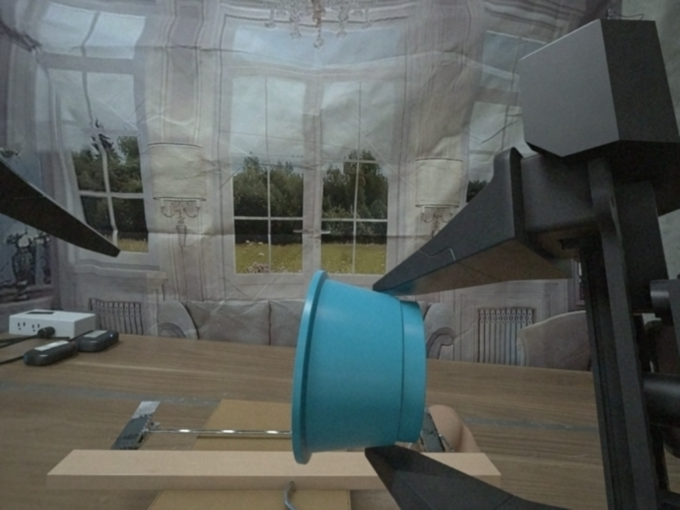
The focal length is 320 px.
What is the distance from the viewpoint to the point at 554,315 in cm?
76.1

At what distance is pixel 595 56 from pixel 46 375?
74.8cm

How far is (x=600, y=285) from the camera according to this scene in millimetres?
87

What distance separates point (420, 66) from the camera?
705mm

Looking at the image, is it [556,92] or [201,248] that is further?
[201,248]

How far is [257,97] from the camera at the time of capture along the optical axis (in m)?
0.662

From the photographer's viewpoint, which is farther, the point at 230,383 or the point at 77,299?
the point at 77,299

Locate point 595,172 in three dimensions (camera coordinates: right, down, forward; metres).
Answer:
(0.061, -0.020, 0.076)

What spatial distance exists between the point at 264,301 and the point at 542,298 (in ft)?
2.164

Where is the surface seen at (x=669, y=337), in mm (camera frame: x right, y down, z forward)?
(123, 30, 119)

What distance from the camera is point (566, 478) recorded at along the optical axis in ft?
1.242

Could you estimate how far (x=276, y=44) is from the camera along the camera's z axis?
682 millimetres

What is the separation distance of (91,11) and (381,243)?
77.5 centimetres

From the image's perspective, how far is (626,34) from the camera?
7.6 cm

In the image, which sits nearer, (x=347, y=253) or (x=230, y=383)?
(x=230, y=383)

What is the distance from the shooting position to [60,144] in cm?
69.1

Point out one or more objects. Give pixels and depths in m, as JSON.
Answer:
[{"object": "wooden trouser hanger", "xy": [216, 474], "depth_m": 0.246}, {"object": "white electronic box", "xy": [39, 325], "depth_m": 0.688}, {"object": "small blue container", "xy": [350, 393], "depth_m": 0.104}]

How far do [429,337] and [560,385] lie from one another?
269 mm
